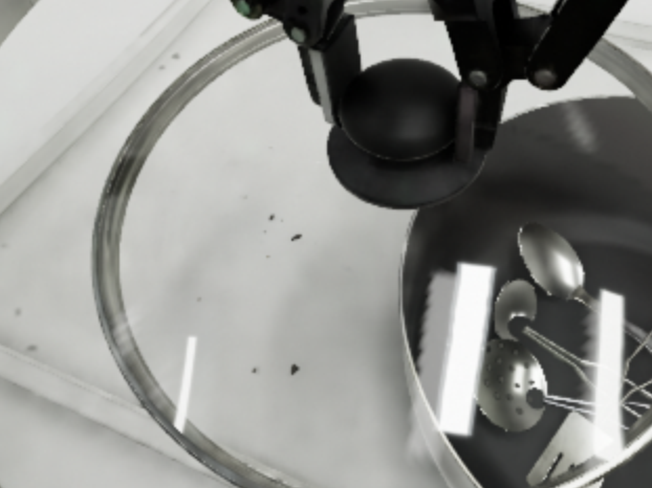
1. the point at x=334, y=32 vs the point at x=82, y=225, which is further away
the point at x=82, y=225
2. What's the depth to the point at x=223, y=11? I need it in cm. Roughly is fine.
around 56 cm
3. how far away is the point at x=5, y=340 from the point at x=378, y=86
I need it in cm. Roughly is fine.
around 31 cm
4. Range to the point at x=5, y=340? I need it in cm. Roughly is fine.
around 40 cm
5. How far into the scene is the point at x=80, y=426, counting from the camera? I need it in cm. Roughly is fine.
around 37 cm
6. I'd like the distance from the camera to the point at x=378, y=86. I need it in cm. Roughly is fine.
around 19 cm
7. Length of the straight line joining the point at x=468, y=13 and the point at x=223, y=11? I need it in cm. Roughly is fine.
around 47 cm
8. I'd like the distance from the camera to the point at x=468, y=13. I need it in cm. Roughly is fine.
around 14 cm
